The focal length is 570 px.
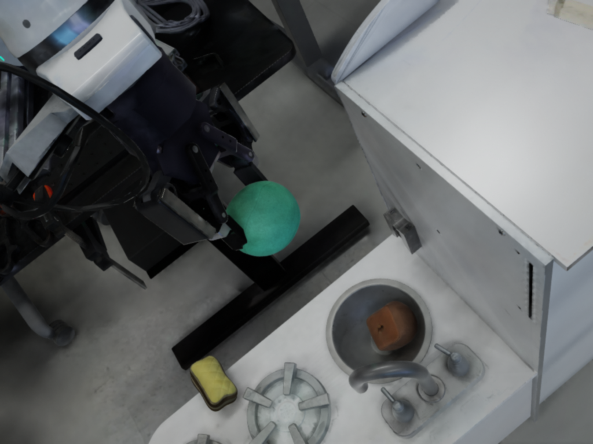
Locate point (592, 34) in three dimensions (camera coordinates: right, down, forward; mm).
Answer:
(279, -177, 535)

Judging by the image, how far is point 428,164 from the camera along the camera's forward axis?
0.53 metres

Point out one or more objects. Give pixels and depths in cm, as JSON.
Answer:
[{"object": "brown plush toy", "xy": [392, 325], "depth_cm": 85.9}, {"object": "green plush toy", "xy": [263, 228], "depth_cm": 48.1}, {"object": "yellow striped plush toy", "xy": [213, 380], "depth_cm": 87.2}, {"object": "grey faucet spout", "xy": [383, 370], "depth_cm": 67.5}, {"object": "faucet handle", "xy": [405, 410], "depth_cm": 75.8}, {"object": "toy fridge door", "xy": [368, 40], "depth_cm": 59.9}]

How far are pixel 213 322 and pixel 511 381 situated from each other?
2.779 ft

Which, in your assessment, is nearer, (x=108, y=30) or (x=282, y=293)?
(x=108, y=30)

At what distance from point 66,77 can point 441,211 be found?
1.305 ft

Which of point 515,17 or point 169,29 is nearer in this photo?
point 515,17

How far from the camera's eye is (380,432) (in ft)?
2.63

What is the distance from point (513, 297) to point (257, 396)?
428 millimetres

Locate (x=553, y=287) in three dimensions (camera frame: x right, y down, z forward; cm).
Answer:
(25.6, 6.5, 56.4)

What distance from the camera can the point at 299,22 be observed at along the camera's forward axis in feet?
5.22

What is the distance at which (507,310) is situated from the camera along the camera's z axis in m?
0.67

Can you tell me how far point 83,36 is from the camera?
0.36m

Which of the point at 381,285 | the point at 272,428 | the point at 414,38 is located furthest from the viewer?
the point at 381,285

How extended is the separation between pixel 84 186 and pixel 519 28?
0.63 meters

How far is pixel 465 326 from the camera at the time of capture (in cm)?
83.0

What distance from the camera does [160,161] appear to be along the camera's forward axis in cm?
42.9

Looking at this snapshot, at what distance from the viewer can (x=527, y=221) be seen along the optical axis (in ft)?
1.56
